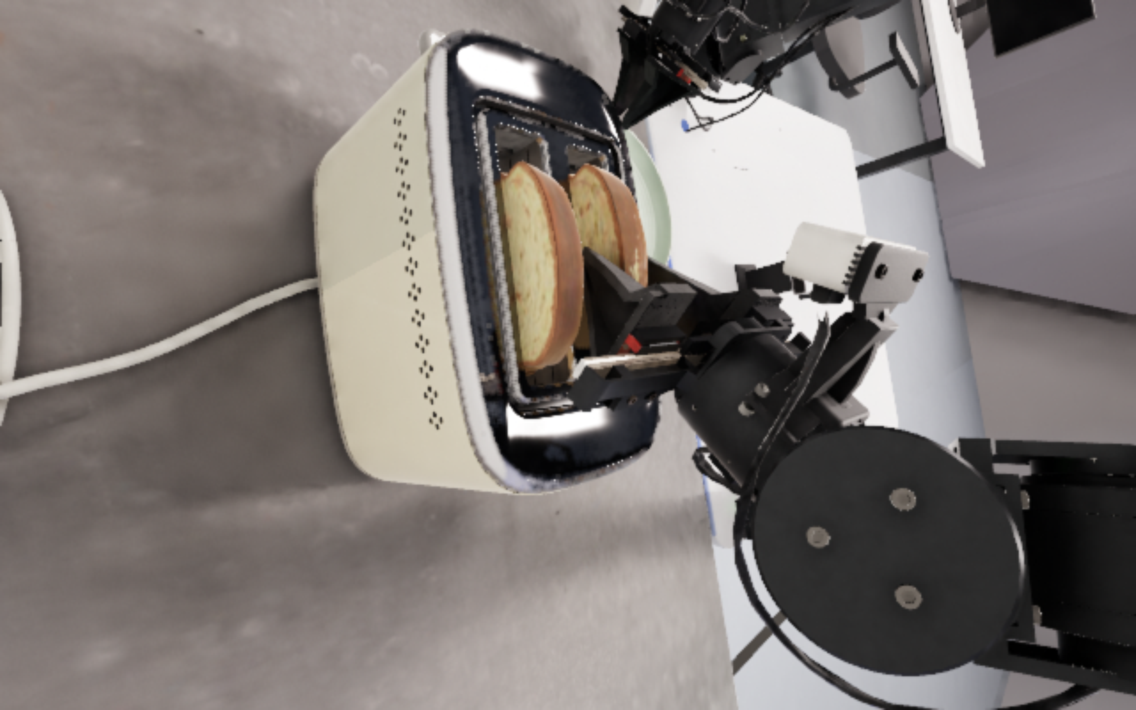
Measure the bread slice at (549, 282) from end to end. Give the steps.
True size ≈ 9.3 cm
Opposite edges: (535, 167), (559, 361)
Apparent size = √((559 - 535)² + (361 - 167)²) = 195 px
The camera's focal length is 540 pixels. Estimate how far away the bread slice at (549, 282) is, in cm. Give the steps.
Depth = focal length × true size / apparent size = 540 × 9.3 / 195 = 25.8 cm
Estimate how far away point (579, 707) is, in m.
0.503
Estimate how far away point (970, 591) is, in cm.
13.1
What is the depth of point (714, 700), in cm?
64.6
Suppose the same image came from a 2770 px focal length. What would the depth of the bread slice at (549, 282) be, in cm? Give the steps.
Depth = focal length × true size / apparent size = 2770 × 9.3 / 195 = 132.1 cm
